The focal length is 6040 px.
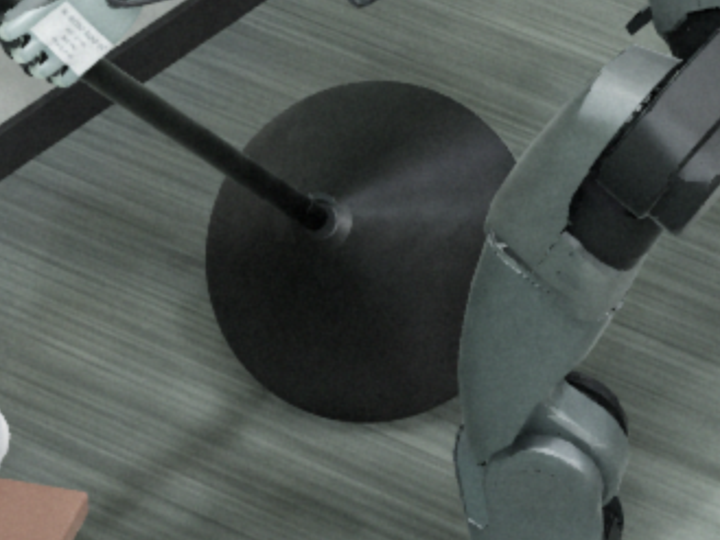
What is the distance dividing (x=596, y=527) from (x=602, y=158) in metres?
0.303

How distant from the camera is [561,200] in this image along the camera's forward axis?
3.892 meters

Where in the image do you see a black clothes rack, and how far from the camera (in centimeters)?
(395, 241), 464.9 centimeters

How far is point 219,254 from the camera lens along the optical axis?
4773 millimetres

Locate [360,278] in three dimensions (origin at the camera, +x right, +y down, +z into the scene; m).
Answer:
(0.000, 0.007, 4.647)

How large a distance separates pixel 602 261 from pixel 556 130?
0.101 meters

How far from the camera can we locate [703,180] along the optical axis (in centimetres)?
384.0

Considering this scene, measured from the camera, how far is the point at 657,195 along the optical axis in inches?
151.69

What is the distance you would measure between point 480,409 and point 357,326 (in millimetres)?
640

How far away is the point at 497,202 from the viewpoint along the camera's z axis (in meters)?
3.941

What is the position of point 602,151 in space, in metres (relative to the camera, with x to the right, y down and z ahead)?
(0.156, -0.076, 3.880)

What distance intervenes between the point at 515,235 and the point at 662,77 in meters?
0.156

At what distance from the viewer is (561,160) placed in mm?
3878

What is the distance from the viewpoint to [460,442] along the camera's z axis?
410.4cm

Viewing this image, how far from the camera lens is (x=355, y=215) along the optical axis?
4630 millimetres
